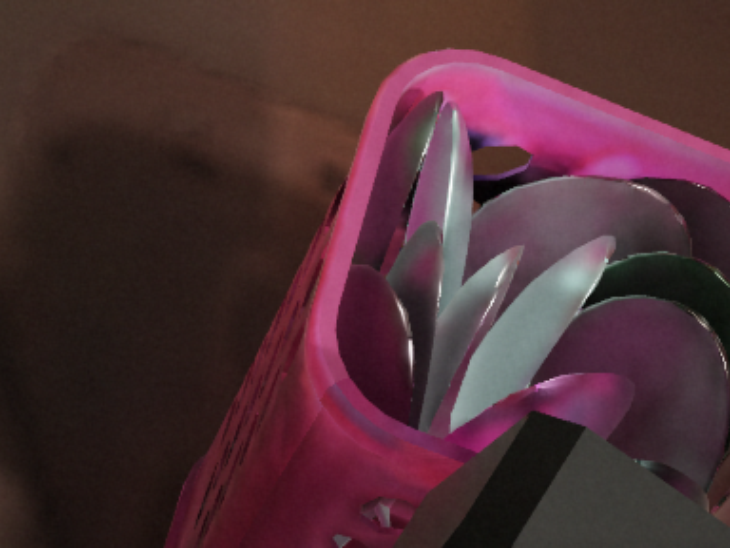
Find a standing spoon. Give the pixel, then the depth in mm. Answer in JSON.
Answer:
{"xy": [506, 360], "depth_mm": 348}

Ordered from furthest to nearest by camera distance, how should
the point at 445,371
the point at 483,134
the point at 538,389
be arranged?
1. the point at 483,134
2. the point at 445,371
3. the point at 538,389

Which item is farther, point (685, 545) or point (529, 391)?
point (529, 391)

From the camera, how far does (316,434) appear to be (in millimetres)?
338

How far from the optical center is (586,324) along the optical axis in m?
0.363

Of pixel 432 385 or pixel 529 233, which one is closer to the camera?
pixel 432 385

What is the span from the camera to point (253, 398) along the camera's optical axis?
1.316 feet

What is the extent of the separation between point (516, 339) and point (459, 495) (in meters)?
0.071

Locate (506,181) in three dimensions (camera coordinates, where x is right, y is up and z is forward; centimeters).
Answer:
(2.4, 1.6, 38.7)

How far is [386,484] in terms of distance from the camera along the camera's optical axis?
337mm

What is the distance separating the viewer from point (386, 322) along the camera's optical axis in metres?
0.330

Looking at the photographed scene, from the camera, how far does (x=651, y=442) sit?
1.205ft

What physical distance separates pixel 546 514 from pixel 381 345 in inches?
3.03

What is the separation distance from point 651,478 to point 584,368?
0.110m

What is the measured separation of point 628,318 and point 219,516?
7.9 cm

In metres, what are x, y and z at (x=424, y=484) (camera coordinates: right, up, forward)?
(0.009, -0.030, 0.332)

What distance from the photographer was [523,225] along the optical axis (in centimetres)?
37.9

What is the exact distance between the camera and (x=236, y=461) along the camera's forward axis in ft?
1.283
